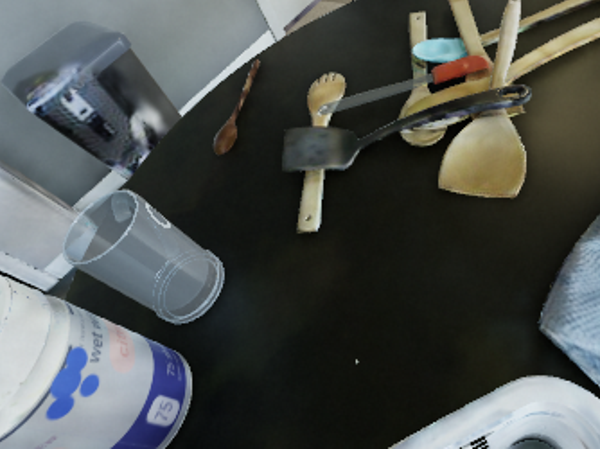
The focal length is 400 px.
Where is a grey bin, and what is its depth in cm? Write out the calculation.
Pixel: (63, 83)
Edges: (61, 132), (130, 50)
Span in pixels = √((130 − 61)² + (132 − 50)²) = 107 px
Actual span ≈ 36.9 cm
Depth = focal length × actual span / span in pixels = 400 × 36.9 / 107 = 137.9 cm
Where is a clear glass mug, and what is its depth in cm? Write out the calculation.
Pixel: (180, 275)
Edges: (79, 214), (217, 296)
Span in pixels = √((217 − 79)² + (296 − 214)²) = 161 px
Actual span ≈ 16.9 cm
Depth = focal length × actual span / span in pixels = 400 × 16.9 / 161 = 42.0 cm
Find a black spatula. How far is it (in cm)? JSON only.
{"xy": [297, 157], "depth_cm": 53.8}
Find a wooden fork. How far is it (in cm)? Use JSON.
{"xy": [309, 191], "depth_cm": 51.4}
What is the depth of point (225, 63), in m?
2.201
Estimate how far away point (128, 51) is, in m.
1.404
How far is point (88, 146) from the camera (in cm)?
143.4
